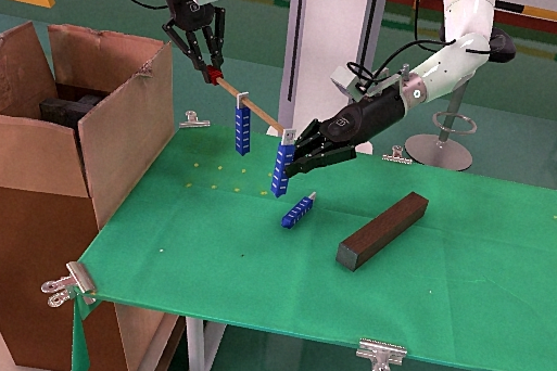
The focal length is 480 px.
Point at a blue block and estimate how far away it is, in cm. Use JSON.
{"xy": [285, 150], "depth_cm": 77.0}
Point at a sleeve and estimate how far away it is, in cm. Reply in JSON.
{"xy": [385, 233], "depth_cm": 90.7}
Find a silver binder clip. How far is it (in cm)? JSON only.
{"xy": [81, 277], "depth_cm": 76.6}
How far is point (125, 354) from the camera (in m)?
1.122
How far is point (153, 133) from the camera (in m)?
1.037
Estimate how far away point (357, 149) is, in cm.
192.9
